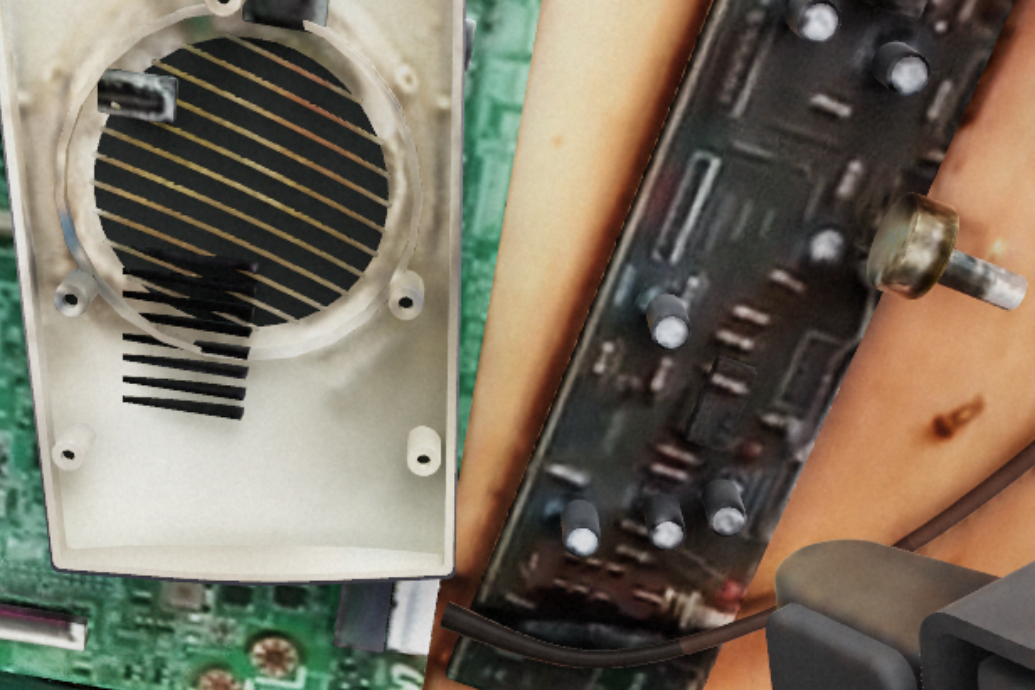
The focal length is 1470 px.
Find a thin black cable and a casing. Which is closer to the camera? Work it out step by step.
Thin black cable: pixel (502, 640), depth ≈ 26.9 cm
Casing: pixel (300, 130), depth ≈ 23.1 cm
Compare the depths: 23.1 < 26.9
Closer to the camera: casing
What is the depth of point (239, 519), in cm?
26.3
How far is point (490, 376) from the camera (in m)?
0.262
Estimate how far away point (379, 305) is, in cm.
23.9
